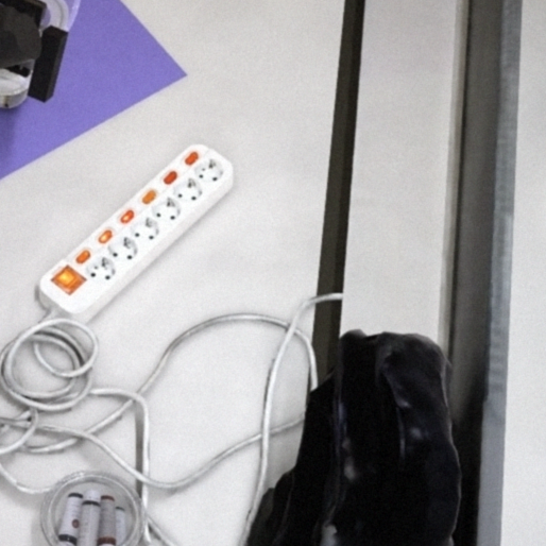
In this photo, does the power strip cable at 147,481 lie less than 200 cm from the point the shot was taken from? Return a boolean.
Answer:
false
Give me the range from the camera to the white power strip at 92,268. In centimetres, please. A rough figure will do. Tell me briefly.
Answer:
291 cm from the camera.
From this vantage point, how far off is the surface at 198,222 (centimetres)? A rough figure will do. Tell me briefly.
Answer:
Somewhere near 298 cm.
